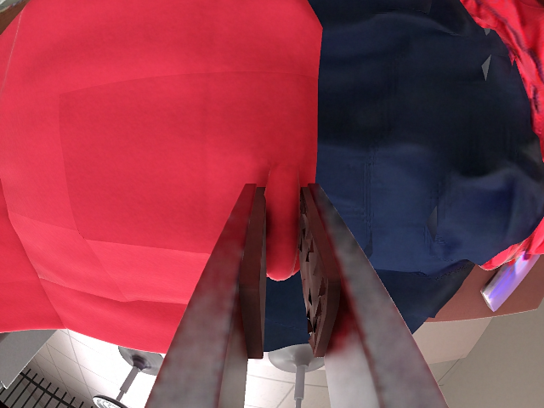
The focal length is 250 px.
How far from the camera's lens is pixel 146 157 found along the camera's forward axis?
86 mm

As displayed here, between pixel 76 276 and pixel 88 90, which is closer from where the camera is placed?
pixel 88 90

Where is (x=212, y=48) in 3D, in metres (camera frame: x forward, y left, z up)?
(0.074, 0.021, 0.053)

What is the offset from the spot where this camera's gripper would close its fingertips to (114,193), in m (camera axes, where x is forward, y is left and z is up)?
(0.012, 0.068, 0.009)

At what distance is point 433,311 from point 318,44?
33.4cm

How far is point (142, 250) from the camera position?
10.1cm

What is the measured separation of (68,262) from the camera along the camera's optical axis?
0.412ft

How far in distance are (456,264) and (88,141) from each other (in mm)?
355

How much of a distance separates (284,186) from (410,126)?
14.2 centimetres

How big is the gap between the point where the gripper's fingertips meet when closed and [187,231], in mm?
40

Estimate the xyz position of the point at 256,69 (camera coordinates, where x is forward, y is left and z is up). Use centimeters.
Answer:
(7.6, 0.5, 4.5)

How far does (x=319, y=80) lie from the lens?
18.4 centimetres

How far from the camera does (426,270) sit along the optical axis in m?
0.204

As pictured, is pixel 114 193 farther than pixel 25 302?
No

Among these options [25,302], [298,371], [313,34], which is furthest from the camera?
[298,371]

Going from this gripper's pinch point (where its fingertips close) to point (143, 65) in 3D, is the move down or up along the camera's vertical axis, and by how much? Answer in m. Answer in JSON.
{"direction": "up", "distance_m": 0.055}

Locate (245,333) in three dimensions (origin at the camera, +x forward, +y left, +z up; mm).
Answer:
(39, 5, -22)

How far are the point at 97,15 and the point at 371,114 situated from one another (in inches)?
7.31

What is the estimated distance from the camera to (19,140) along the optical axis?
86 millimetres

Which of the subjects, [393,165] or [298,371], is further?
[298,371]

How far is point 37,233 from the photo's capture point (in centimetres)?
11.5

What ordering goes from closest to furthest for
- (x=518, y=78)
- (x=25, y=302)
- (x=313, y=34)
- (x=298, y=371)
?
(x=313, y=34) → (x=518, y=78) → (x=25, y=302) → (x=298, y=371)

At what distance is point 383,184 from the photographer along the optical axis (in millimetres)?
160

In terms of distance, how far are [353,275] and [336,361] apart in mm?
15

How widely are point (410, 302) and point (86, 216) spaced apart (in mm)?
337

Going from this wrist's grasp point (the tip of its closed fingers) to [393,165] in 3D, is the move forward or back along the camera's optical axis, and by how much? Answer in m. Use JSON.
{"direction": "forward", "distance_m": 0.076}

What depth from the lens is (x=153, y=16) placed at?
0.067 metres
